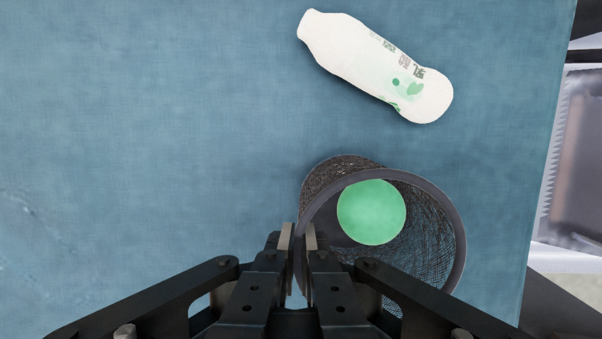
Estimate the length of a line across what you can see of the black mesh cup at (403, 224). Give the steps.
Actual span ≈ 8.2 cm
Endpoints: (297, 223), (463, 225)
Span in pixels = √((463 - 297)² + (225 - 223)²) = 166 px
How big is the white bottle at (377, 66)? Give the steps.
Actual span ≈ 11.3 cm
Endpoints: (306, 23), (446, 108)
Span in pixels = √((446 - 306)² + (108 - 23)²) = 164 px
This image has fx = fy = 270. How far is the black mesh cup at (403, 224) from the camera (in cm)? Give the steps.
Depth = focal length × actual span / span in pixels = 270 × 8.2 / 166 = 13.3 cm
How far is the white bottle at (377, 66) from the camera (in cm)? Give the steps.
Depth = focal length × actual span / span in pixels = 270 × 11.3 / 164 = 18.6 cm
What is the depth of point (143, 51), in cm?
21.6
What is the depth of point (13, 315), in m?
0.260
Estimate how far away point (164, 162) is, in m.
0.232
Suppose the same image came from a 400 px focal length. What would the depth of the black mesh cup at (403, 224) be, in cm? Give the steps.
Depth = focal length × actual span / span in pixels = 400 × 8.2 / 166 = 19.8 cm
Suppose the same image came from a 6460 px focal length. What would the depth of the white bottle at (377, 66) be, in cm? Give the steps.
Depth = focal length × actual span / span in pixels = 6460 × 11.3 / 164 = 445.1 cm
